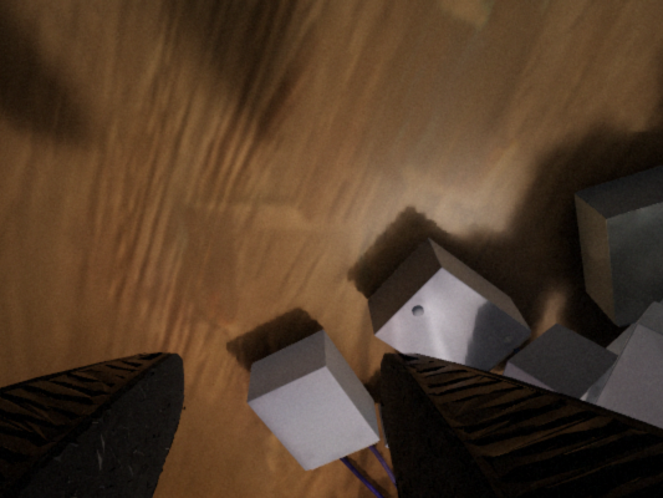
spatial distance point (413, 19) to the white block at (295, 410) (cm):
10.2
3D dist point (452, 369) to point (243, 350) (cm):
8.8
point (338, 49) depth value (cm):
11.6
